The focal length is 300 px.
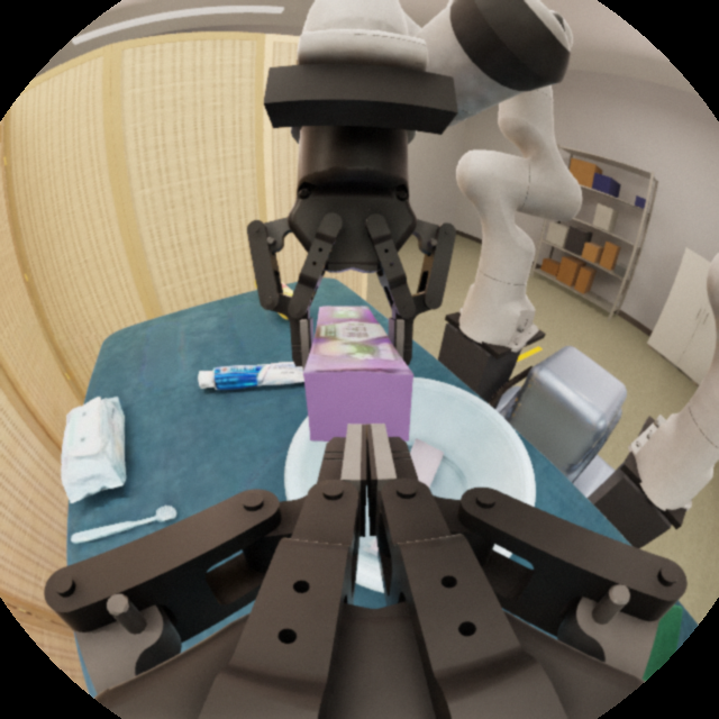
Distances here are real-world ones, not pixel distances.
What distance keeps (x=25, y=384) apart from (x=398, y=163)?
3.209 ft

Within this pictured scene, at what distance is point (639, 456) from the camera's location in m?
0.324

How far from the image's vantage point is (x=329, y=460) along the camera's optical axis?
8.8 cm

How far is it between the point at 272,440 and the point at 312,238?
30.6 cm

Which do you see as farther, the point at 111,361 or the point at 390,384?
the point at 111,361

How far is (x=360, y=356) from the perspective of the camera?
0.545 feet

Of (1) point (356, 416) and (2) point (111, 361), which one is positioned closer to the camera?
(1) point (356, 416)

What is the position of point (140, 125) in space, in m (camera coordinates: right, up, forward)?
(-0.691, 0.741, 0.543)

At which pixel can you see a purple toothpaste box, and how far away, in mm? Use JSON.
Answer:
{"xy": [373, 371], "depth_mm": 146}

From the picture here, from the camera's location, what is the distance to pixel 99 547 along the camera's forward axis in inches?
8.64

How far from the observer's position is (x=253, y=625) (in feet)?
0.087

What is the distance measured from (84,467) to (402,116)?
0.500 metres

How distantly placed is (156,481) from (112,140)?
3.272 ft

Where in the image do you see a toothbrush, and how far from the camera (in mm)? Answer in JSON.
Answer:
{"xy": [162, 513], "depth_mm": 270}

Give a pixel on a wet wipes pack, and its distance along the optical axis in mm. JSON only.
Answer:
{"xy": [101, 438], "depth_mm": 296}

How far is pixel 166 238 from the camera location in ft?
2.717

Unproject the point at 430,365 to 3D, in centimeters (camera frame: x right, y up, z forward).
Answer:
(13.2, -1.1, 53.9)

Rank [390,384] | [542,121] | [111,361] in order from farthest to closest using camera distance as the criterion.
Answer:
[111,361] > [542,121] > [390,384]

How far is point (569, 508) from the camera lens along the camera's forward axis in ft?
0.982

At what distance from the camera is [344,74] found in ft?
0.304
